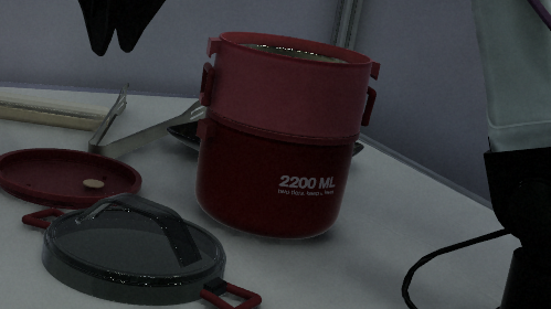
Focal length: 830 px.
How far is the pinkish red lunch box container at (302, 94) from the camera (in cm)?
78.3
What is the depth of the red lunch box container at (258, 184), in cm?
77.5
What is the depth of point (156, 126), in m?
1.004
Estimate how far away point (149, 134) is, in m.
0.990
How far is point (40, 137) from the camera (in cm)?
97.2
